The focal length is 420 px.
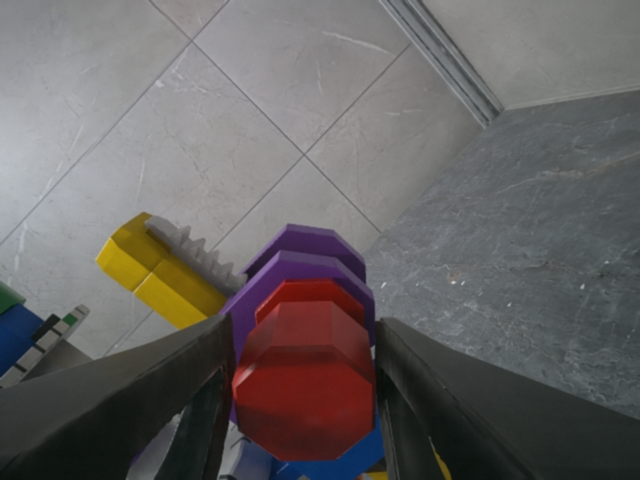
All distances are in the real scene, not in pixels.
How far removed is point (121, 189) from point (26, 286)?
0.24 metres

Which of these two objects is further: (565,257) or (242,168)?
(242,168)

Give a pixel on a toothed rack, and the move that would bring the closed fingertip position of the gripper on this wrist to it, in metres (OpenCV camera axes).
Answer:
(139, 247), offset (-0.051, -0.024, 0.019)

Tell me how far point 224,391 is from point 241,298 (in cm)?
3.4

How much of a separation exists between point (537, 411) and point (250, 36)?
2.420ft

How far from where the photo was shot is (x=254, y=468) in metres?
0.16

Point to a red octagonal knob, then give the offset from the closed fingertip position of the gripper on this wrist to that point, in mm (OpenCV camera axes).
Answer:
[278, 374], offset (-5, 3, -17)

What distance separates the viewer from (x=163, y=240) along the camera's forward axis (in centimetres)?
13.3

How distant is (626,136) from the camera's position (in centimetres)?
38.8

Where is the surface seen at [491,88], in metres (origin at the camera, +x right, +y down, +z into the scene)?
(0.293, -0.258, 0.715)

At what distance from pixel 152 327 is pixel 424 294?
53.0cm

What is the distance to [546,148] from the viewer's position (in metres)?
0.48

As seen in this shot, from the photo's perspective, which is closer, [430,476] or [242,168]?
[430,476]

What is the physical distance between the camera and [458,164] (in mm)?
651

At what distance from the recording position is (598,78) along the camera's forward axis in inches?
19.84

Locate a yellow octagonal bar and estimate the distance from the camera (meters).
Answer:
(166, 293), 0.133 meters

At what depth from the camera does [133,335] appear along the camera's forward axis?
763mm

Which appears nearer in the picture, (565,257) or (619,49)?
(565,257)

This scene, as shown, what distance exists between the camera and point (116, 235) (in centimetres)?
12.6

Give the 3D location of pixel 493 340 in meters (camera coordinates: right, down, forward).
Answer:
(0.137, 0.080, 0.332)
